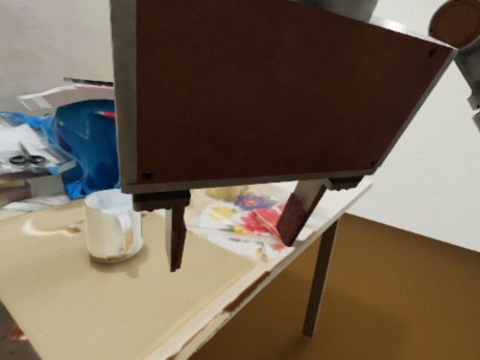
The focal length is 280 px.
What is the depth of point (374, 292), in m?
1.590
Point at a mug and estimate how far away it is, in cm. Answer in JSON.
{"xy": [111, 206], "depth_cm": 47.9}
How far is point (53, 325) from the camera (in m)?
0.323
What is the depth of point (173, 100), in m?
0.096
